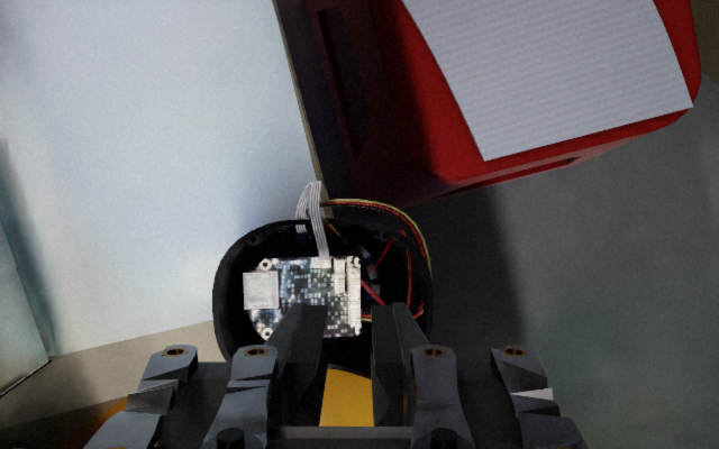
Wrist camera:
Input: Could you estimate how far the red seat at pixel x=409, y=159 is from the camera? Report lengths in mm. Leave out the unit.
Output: 556
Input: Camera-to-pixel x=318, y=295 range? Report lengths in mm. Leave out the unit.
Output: 243
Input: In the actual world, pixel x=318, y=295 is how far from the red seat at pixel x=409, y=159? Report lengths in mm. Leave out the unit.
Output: 333
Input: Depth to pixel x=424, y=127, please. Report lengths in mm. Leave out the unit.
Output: 543
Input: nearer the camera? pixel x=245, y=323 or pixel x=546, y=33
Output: pixel x=245, y=323
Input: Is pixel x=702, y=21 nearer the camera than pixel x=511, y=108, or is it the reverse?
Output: pixel x=511, y=108
